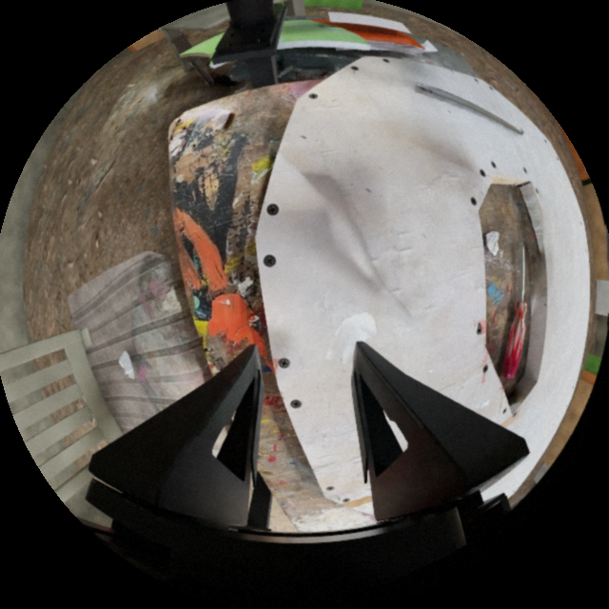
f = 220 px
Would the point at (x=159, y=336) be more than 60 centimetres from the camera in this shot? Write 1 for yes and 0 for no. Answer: 0
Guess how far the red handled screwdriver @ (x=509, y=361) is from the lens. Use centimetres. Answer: 17.1 centimetres
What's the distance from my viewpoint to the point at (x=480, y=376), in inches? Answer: 6.0 inches
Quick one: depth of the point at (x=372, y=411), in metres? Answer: 0.079 metres
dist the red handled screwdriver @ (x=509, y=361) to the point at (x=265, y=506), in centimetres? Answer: 51.6 centimetres
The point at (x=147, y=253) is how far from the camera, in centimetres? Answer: 26.5 centimetres
